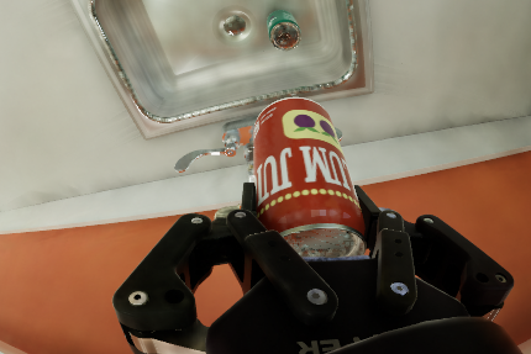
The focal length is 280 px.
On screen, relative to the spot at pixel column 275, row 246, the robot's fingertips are higher.
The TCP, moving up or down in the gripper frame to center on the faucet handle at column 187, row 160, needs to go 8.6 centimeters down.
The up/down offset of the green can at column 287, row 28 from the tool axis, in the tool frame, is 14.9 centimeters up.
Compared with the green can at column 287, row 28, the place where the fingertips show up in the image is lower.
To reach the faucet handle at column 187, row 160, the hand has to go left.
